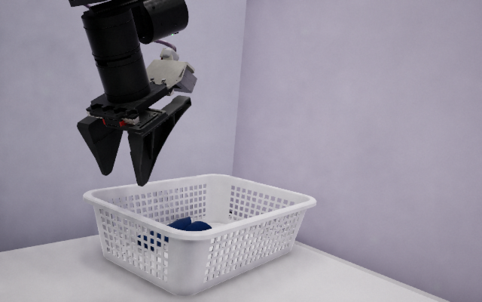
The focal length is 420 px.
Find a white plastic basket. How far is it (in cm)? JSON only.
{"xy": [215, 260], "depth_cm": 71.6}
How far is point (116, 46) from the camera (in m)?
0.486
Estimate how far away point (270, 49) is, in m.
0.952
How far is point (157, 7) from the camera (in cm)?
51.3
